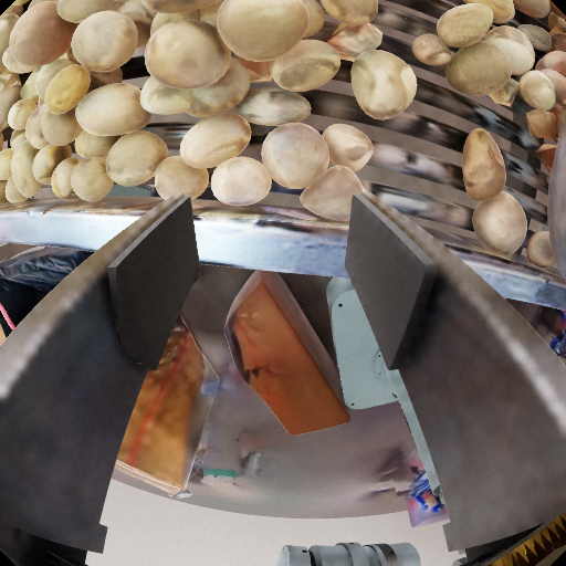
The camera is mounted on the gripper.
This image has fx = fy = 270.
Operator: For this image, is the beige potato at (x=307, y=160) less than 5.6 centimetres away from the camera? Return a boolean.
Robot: False
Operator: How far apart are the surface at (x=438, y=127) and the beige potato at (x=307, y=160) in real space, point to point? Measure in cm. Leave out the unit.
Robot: 11.5
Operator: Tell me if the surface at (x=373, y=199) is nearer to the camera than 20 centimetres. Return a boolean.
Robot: True
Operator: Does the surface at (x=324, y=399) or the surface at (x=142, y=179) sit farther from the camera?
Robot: surface at (x=324, y=399)
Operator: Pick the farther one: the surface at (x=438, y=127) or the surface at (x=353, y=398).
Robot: surface at (x=353, y=398)
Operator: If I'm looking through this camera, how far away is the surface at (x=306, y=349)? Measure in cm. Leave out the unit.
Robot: 89.0
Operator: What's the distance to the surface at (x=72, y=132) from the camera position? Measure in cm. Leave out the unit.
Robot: 12.7
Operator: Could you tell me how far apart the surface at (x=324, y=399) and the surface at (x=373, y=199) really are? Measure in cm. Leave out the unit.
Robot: 97.6
